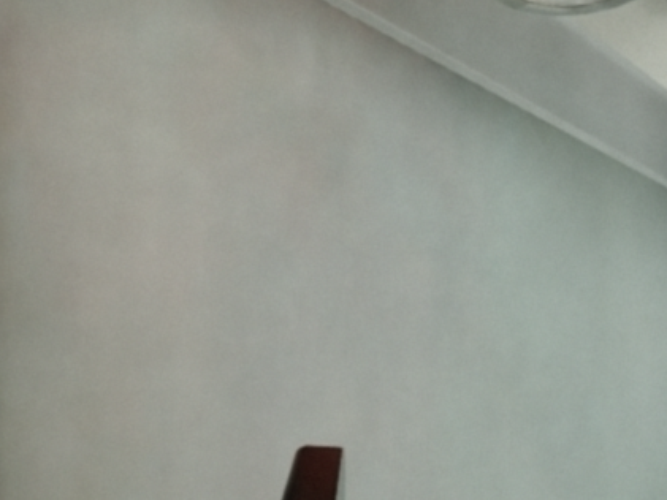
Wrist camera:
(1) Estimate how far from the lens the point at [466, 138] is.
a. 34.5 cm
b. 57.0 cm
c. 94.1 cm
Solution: c. 94.1 cm
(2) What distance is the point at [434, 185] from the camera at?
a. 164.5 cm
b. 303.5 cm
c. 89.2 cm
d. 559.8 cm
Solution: c. 89.2 cm
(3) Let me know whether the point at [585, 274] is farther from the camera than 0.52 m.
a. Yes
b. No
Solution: a. Yes
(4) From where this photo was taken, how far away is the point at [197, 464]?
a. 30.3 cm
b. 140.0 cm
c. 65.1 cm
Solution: c. 65.1 cm
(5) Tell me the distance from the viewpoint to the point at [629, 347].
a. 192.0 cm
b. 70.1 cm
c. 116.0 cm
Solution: c. 116.0 cm
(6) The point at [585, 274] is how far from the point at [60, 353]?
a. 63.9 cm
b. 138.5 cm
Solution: a. 63.9 cm
